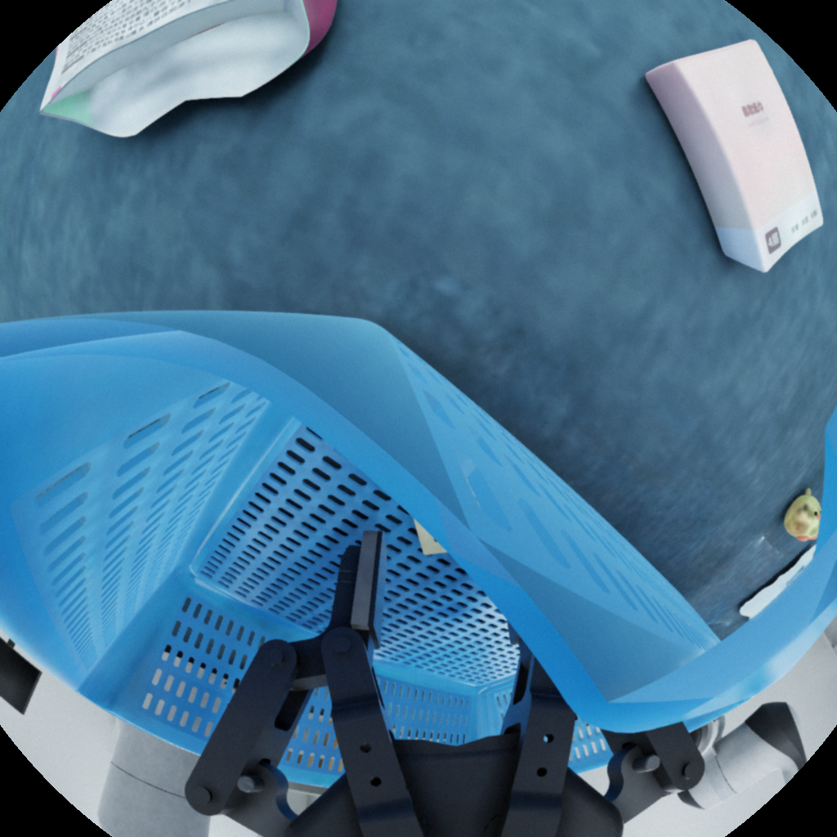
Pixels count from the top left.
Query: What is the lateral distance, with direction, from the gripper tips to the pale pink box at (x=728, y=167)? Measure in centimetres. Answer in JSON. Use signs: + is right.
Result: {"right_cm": 8.3}
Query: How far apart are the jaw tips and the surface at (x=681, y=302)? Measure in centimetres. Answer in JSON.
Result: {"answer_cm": 12.6}
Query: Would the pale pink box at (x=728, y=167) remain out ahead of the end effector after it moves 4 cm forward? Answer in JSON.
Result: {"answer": false}
